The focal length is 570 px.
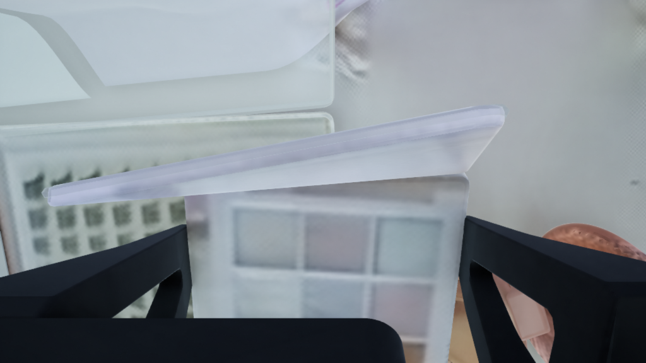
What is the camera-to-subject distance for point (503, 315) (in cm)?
13.9

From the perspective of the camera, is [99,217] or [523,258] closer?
[523,258]

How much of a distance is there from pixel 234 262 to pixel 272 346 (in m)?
0.082

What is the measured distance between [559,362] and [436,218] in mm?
59

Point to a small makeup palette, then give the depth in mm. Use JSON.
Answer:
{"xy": [409, 189], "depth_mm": 148}

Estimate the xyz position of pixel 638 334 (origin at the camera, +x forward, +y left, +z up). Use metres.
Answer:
(0.083, -0.046, -0.022)

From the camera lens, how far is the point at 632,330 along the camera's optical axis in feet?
0.271

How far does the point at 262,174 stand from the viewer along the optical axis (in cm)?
8.8

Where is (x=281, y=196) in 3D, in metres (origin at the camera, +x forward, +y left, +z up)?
(0.149, 0.011, -0.004)

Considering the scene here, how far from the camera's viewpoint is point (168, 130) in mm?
217

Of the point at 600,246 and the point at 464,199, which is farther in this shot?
the point at 600,246

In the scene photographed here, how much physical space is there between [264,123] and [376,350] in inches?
5.97

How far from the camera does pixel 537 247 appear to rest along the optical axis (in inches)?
4.29

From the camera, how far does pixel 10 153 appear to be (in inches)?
8.65

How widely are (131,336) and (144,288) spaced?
1.77 inches

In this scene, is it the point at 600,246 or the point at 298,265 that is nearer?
the point at 298,265

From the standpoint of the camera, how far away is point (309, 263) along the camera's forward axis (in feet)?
0.514

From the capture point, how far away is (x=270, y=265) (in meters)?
0.157
